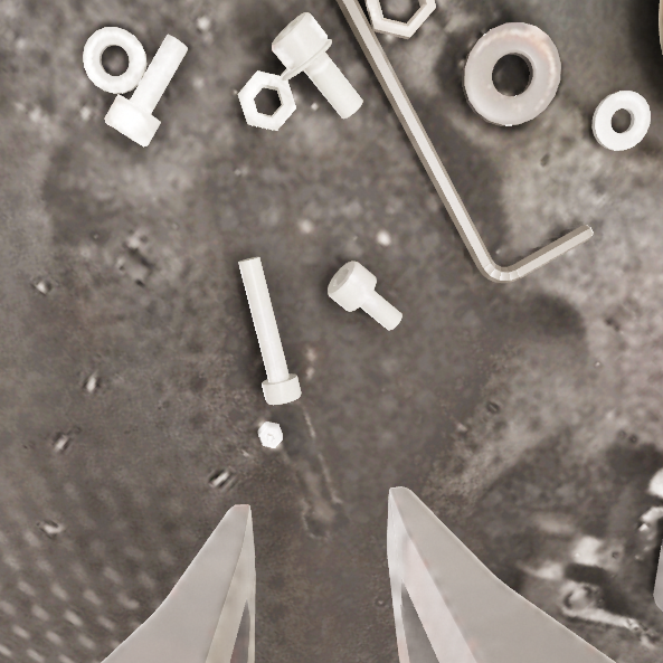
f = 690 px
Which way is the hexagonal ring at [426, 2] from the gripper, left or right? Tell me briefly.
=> Right, that's it.
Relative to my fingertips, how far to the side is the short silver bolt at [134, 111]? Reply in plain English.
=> Roughly 3.4 centimetres to the left for the short silver bolt at [134, 111].
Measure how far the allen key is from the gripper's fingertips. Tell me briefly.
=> approx 9.7 centimetres
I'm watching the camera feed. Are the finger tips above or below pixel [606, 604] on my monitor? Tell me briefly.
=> The finger tips appear above pixel [606, 604] in the image.
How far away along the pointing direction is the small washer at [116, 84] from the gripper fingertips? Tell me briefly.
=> 6.2 centimetres along the approach axis.
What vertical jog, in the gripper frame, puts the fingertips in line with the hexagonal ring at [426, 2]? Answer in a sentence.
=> For the arm to point straight at the hexagonal ring at [426, 2], its up/down shift in gripper coordinates is 7.6 centimetres up.
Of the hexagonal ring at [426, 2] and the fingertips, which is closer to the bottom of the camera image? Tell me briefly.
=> The fingertips are nearer the bottom of the camera image than the hexagonal ring at [426, 2].
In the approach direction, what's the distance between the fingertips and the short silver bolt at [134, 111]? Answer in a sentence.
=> It's 5.4 centimetres.
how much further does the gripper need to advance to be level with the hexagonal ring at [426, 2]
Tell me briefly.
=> The hexagonal ring at [426, 2]: 6.3 centimetres.
